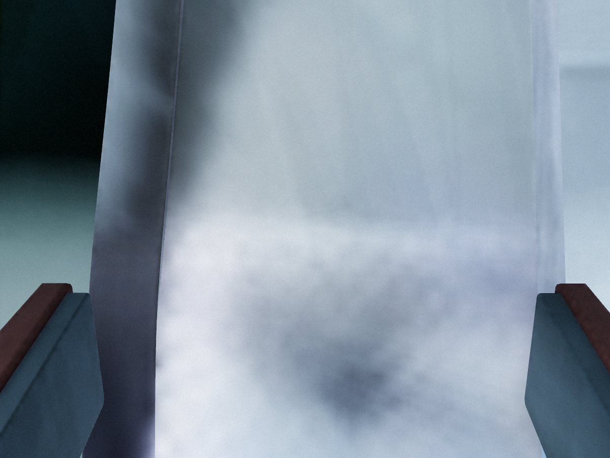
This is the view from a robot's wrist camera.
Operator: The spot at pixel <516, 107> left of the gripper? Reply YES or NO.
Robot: NO
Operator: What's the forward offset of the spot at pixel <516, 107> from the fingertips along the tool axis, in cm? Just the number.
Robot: 4.0
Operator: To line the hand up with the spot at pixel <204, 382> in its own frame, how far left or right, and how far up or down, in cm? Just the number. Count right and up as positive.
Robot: [-2.2, -2.6]
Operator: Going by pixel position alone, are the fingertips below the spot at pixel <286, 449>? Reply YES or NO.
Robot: NO
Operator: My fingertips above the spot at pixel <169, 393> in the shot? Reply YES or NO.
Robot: YES
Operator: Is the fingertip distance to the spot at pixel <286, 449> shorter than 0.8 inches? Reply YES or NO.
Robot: NO
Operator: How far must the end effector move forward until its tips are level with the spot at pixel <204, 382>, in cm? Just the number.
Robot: 1.8
